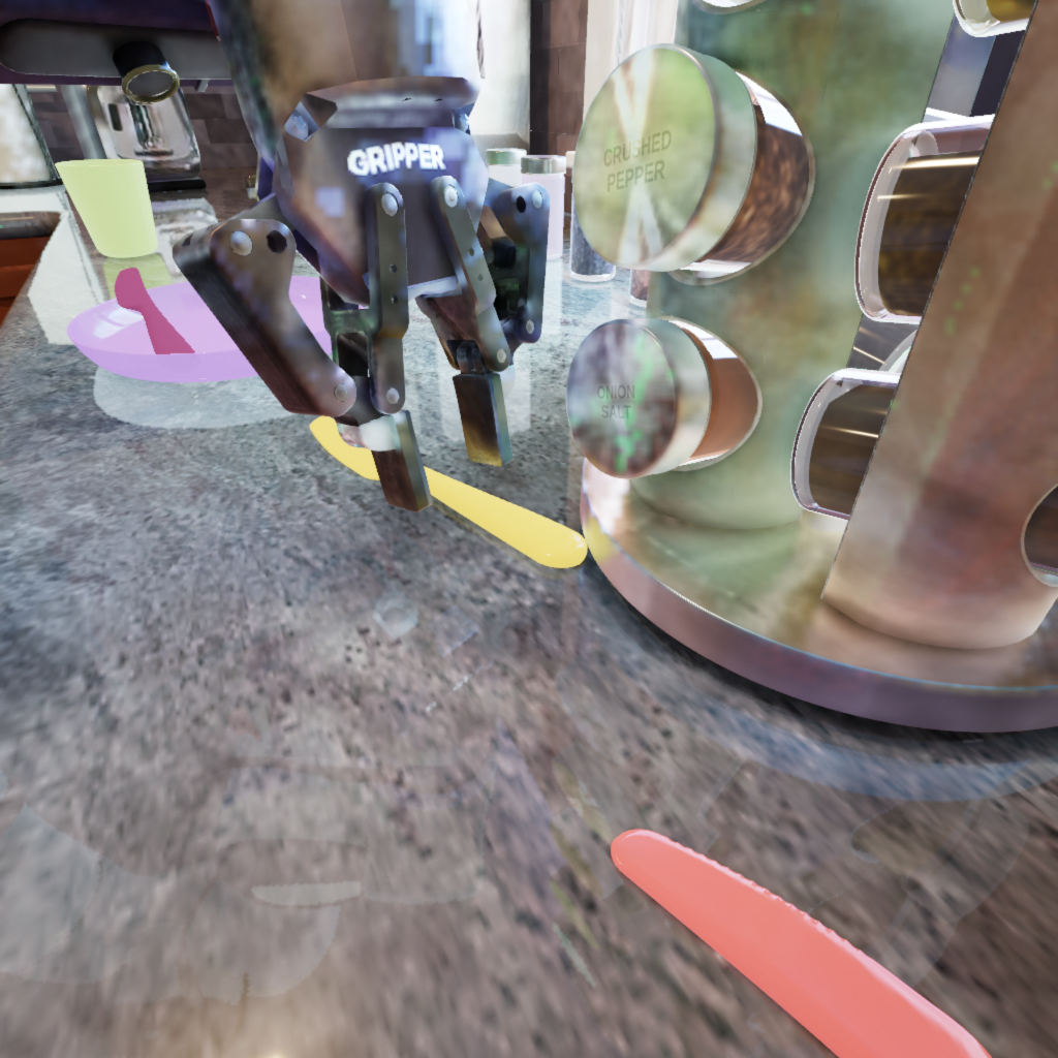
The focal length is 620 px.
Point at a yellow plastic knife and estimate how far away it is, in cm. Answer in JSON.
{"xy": [496, 511], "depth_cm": 24.3}
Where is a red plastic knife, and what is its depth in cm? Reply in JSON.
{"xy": [863, 1009], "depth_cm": 11.4}
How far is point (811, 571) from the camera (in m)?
0.185
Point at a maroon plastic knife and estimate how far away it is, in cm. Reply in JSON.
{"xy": [157, 323], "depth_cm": 40.4}
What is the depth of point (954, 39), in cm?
21.1
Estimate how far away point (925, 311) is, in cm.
12.9
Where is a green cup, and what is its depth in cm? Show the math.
Pixel: (122, 222)
Edges: (98, 159), (116, 257)
Apparent size = √((116 − 98)² + (257 − 159)²) = 100 px
Physical size ≈ 10.5 cm
Distance = focal length × physical size ÷ apparent size = 620 × 10.5 ÷ 100 = 65.1 cm
